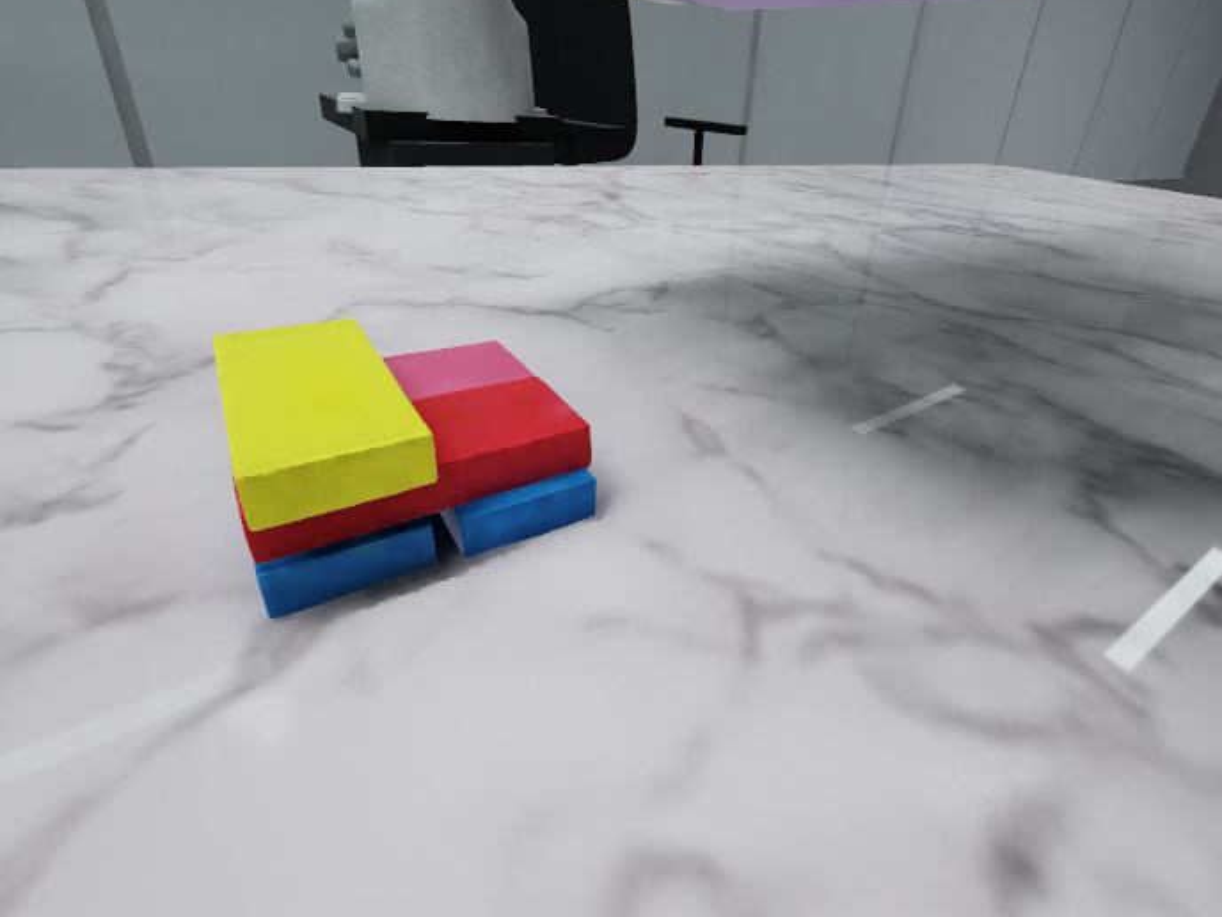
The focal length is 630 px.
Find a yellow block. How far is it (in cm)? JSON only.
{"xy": [340, 441], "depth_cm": 7.0}
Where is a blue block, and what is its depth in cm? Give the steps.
Pixel: (546, 514)
Edge pixels: (452, 534), (596, 490)
Apparent size = √((596 − 452)² + (534 − 490)²) = 151 px
Actual size ≈ 2.0 cm
Depth = focal length × actual size / apparent size = 630 × 2.0 / 151 = 8.3 cm
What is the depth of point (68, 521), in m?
0.086
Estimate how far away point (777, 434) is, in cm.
12.2
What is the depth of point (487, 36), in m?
0.524
